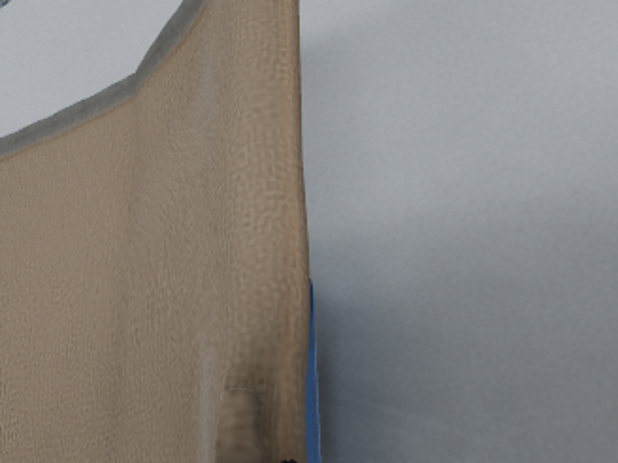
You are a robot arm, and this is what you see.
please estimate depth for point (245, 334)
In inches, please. About 6in.
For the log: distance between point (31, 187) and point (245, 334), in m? About 0.18m.
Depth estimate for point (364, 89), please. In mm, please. About 338mm.
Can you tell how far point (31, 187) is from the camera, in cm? About 30cm.
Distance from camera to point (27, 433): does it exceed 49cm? No.
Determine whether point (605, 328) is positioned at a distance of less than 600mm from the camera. Yes.
